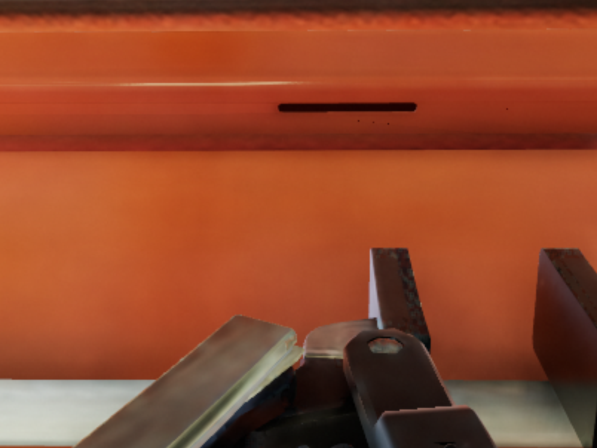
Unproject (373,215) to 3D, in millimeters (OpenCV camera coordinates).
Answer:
(18, -2, 211)

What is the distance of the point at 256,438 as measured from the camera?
11.7 centimetres

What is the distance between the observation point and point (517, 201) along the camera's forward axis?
0.697 feet

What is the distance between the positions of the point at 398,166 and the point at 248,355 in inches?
4.35

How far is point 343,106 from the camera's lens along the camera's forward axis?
216 mm

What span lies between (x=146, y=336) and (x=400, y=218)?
65 mm

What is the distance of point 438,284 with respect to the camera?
0.20 metres

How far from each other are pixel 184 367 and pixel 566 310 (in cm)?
7.1

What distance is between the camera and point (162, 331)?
0.19 metres

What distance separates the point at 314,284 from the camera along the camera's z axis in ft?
0.66

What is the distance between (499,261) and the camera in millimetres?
203

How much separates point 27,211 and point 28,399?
64 mm

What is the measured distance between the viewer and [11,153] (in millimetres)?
219

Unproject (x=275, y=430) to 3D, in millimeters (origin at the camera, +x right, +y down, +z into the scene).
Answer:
(-3, 27, 117)

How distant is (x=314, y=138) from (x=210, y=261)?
1.71 inches

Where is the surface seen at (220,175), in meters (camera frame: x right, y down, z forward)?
(-0.019, -0.012, 0.216)

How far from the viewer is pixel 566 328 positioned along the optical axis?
0.495 ft
